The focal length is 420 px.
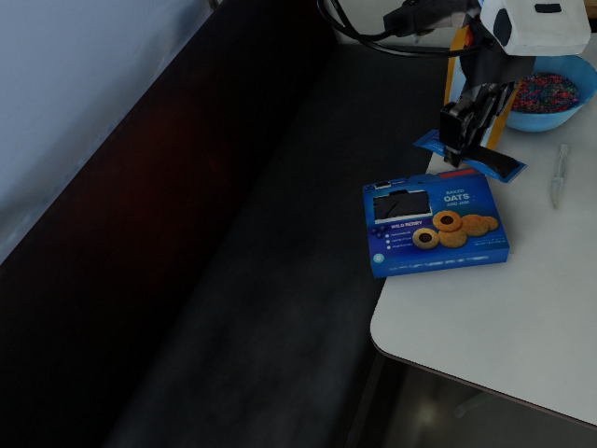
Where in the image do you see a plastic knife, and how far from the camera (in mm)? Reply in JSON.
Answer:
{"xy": [562, 161], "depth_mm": 702}

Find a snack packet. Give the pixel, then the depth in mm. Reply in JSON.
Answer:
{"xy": [513, 167], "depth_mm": 520}

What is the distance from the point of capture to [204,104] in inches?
40.84

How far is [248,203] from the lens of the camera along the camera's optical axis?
1182 mm

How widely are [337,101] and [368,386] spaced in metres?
0.860

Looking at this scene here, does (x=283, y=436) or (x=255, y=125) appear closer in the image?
(x=283, y=436)

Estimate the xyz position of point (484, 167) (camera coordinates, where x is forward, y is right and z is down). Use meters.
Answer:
(0.517, 0.227, -0.069)

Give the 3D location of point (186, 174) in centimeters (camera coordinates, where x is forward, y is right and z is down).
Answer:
(100.8, -26.8, -11.9)

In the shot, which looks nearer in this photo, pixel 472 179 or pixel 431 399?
pixel 472 179

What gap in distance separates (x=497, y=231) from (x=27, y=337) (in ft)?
2.640

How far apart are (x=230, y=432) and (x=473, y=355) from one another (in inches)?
20.30

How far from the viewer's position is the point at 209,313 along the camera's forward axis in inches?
39.68

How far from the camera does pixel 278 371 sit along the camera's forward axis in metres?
0.886

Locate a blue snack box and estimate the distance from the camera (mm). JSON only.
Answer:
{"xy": [443, 211], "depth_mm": 660}

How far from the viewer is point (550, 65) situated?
78.0 cm

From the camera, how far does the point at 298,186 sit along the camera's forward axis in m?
1.172

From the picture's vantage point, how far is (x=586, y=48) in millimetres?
840

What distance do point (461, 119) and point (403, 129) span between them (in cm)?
78.2

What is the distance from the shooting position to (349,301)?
3.085 ft

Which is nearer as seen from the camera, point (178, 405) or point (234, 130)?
point (178, 405)
